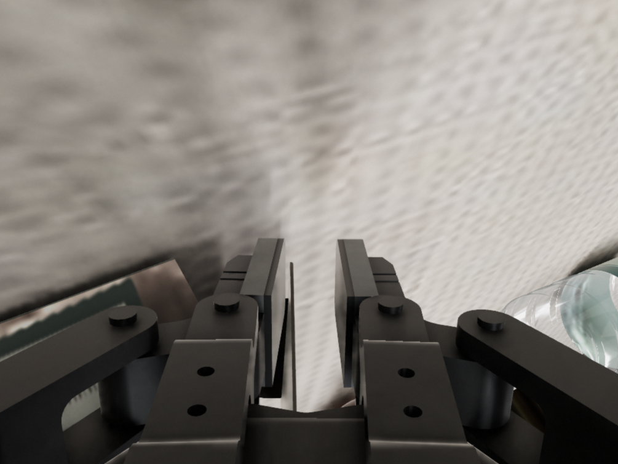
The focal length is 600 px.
Is the distance from the camera to the spot at column 339, row 384 smaller than the distance from the camera to the spot at column 387, row 208?
[A] No
[B] Yes
[A]
So how far away from us is the spot at column 33, row 154 in this picture?
[A] 21.0 centimetres
[B] 12.3 centimetres
[C] 7.2 centimetres
[B]
Say the depth of the spot at column 503, row 463.
[A] 10.5 centimetres
[B] 16.6 centimetres
[C] 6.7 centimetres
[A]
What is the distance between the camera and the spot at column 337, row 352?
[A] 6.2 centimetres
[B] 17.1 centimetres
[C] 28.5 centimetres
[D] 10.3 centimetres
[C]
distance camera the spot at column 144, row 308
[A] 43.3 centimetres
[B] 22.4 centimetres
[C] 11.6 centimetres
[C]
Camera-to-spot at column 155, row 170 range?
[A] 3.0 centimetres
[B] 30.9 centimetres
[C] 6.5 centimetres
[D] 14.2 centimetres
[D]
